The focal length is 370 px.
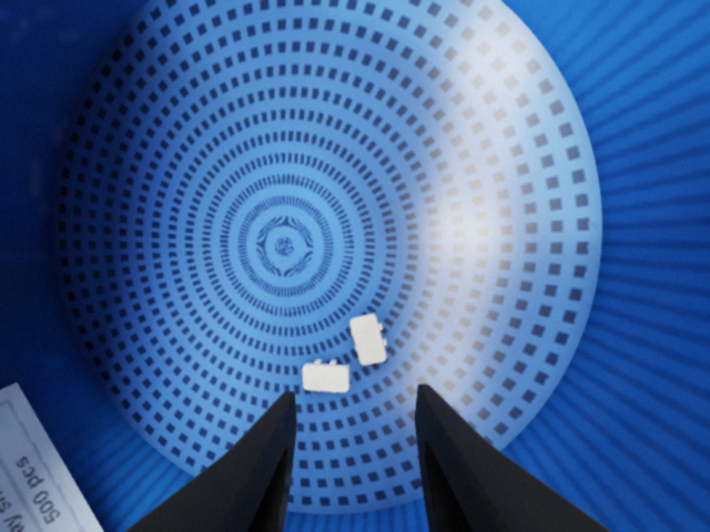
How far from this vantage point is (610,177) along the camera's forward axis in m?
0.151

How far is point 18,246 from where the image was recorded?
0.672 feet

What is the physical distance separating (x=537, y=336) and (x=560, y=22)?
0.130 m

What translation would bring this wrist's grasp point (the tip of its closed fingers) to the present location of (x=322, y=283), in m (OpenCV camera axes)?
(-0.017, -0.032, 0.077)

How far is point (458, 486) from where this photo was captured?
6.8 centimetres

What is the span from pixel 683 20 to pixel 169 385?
270mm

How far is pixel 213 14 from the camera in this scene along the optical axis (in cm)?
18.4

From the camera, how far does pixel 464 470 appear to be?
65 millimetres

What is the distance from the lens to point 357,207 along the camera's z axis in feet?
0.585

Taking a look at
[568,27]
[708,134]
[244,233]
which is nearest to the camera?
[708,134]

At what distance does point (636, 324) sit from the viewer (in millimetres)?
141

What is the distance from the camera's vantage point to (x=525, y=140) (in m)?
0.161

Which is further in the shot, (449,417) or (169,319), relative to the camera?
(169,319)

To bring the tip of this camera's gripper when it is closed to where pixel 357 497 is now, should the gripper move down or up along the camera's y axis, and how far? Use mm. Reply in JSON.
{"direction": "down", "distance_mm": 81}

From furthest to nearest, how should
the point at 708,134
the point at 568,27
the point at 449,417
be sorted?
the point at 568,27 > the point at 708,134 > the point at 449,417

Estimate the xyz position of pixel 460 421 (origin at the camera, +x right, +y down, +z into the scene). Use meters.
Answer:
(0.023, 0.034, 0.081)

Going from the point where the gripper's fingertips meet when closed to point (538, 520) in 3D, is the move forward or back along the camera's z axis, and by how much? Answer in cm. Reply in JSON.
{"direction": "back", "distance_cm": 5.8}

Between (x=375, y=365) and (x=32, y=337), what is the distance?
0.192 meters

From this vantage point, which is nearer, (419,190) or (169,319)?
(419,190)

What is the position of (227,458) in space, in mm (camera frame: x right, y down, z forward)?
(-24, 37, 71)

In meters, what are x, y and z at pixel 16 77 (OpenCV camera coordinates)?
(-0.169, -0.094, 0.183)

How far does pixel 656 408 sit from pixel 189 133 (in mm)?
235

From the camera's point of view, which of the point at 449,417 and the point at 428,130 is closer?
the point at 449,417

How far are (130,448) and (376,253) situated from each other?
0.181 metres

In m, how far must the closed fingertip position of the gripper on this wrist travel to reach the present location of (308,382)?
0.082

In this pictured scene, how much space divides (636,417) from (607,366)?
2.1cm

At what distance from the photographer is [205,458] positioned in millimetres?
210
